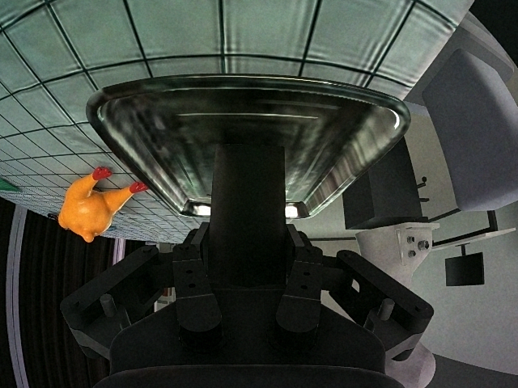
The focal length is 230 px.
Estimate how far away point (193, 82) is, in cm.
8.4
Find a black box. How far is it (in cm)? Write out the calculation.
Position in the image: (246, 214)
Edges: (210, 215), (285, 215)
Size in the image = 285 - 210 = 75 px
True size ~ 4.6 cm
Depth = focal length * true size / size in the image = 230 * 4.6 / 75 = 14.1 cm
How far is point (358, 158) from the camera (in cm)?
15.9
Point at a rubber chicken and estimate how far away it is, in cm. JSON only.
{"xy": [88, 208], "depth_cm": 22.8}
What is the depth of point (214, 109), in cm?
12.8
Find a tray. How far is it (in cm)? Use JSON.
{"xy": [306, 122], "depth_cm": 14.1}
